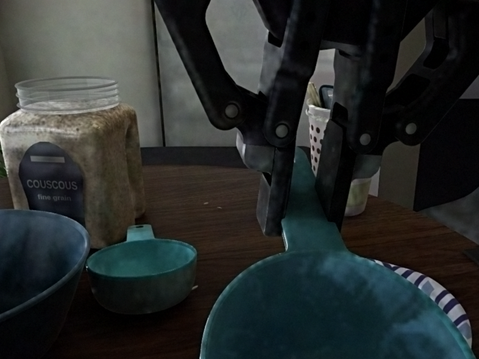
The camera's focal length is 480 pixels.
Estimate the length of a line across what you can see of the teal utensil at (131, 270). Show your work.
Real size ≈ 7.7 cm
Edge pixels: (89, 279), (196, 258)
Size in the image = √((196 - 89)² + (279 - 258)²) = 109 px
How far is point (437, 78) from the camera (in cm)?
18.1
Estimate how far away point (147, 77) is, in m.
1.932
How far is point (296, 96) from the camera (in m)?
0.168
